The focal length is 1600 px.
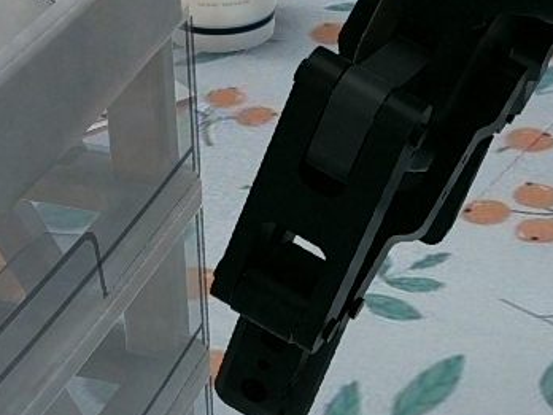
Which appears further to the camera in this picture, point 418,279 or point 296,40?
point 296,40

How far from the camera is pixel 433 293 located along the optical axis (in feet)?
2.130

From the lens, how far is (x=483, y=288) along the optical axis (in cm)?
65.1

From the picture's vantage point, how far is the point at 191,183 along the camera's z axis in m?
0.467

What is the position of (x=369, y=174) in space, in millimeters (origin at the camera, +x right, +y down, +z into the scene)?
(17, -6, 298)

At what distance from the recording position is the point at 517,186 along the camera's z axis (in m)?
0.723

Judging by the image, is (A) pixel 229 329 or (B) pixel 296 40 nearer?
(A) pixel 229 329

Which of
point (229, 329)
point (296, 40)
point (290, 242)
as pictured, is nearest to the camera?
point (290, 242)

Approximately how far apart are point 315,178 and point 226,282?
0.029 metres

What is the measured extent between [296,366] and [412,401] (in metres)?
0.249

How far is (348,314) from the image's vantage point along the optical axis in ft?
1.109

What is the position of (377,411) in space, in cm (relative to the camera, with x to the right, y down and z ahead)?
(3.7, 7.4, 58.4)

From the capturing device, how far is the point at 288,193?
1.007 feet

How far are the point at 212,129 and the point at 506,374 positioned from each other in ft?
0.774

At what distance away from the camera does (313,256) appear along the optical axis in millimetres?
340

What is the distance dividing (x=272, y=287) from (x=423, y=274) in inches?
13.71

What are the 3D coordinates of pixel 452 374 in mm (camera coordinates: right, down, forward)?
(66, 63, 602)

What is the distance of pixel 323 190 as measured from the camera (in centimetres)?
30.6

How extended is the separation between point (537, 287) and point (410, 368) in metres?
0.077

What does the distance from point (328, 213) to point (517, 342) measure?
1.075ft

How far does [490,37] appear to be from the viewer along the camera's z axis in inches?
12.85

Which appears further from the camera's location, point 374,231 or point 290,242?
point 290,242

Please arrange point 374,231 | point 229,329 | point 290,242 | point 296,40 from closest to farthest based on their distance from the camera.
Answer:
1. point 374,231
2. point 290,242
3. point 229,329
4. point 296,40
